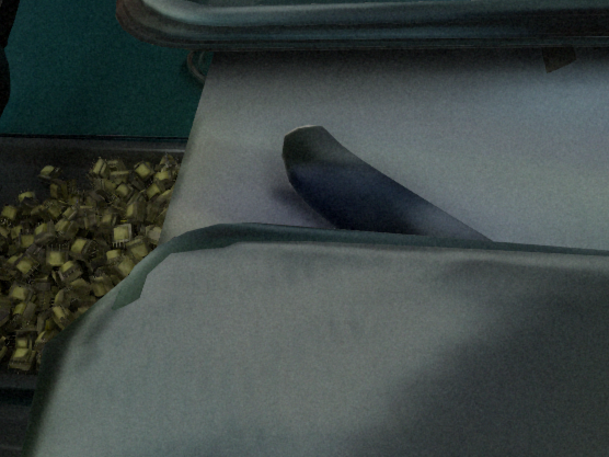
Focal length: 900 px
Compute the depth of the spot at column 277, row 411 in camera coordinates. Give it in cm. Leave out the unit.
22
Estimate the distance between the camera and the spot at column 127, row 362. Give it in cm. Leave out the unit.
24
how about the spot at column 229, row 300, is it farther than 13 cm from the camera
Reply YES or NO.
YES
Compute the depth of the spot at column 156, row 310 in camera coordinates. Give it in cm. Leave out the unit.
25
